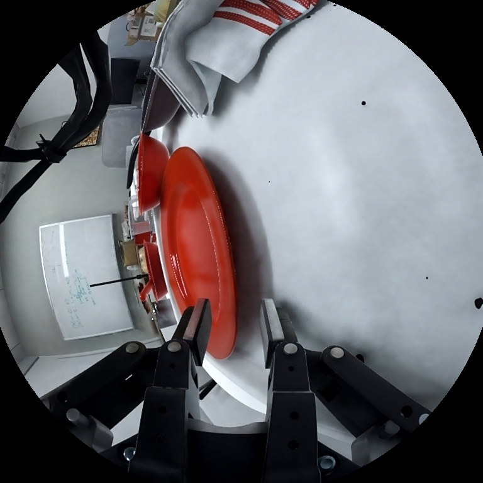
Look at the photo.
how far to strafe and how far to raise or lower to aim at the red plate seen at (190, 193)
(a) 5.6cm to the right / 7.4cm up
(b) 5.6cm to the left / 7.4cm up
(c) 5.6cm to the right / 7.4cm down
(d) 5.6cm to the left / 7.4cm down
(b) 5.6cm to the left / 7.4cm up
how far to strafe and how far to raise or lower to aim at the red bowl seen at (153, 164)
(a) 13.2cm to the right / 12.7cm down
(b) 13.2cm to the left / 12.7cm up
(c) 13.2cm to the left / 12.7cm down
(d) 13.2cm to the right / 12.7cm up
(b) 13.2cm to the left / 12.7cm up
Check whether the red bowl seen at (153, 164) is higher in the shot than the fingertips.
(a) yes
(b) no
(a) yes
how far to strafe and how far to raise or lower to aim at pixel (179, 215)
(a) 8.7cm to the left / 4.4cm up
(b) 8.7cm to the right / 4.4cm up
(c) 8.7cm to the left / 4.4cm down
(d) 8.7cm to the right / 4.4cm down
(a) 8.7cm to the left / 4.4cm up
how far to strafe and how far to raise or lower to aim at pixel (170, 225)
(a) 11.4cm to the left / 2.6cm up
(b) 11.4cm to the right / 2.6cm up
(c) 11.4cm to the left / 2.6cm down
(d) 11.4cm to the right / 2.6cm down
(a) 11.4cm to the left / 2.6cm up
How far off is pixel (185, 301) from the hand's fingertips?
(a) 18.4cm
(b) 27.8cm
(a) 18.4cm
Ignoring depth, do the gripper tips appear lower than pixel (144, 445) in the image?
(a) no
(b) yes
(a) no
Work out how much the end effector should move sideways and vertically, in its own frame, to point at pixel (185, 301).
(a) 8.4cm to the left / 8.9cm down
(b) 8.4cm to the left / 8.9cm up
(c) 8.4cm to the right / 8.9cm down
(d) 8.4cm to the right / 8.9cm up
(a) 8.4cm to the left / 8.9cm down
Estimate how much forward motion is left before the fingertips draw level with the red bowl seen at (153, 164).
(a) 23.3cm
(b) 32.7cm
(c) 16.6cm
(c) 16.6cm
